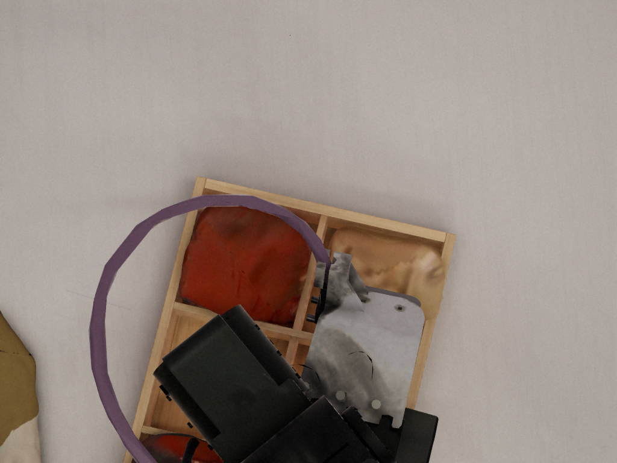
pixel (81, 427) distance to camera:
1.26 metres
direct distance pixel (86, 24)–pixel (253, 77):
0.11 metres
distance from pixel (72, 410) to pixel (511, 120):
0.33 metres
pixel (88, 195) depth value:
1.27 metres
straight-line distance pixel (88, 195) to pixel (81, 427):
0.15 metres
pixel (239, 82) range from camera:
1.28 metres
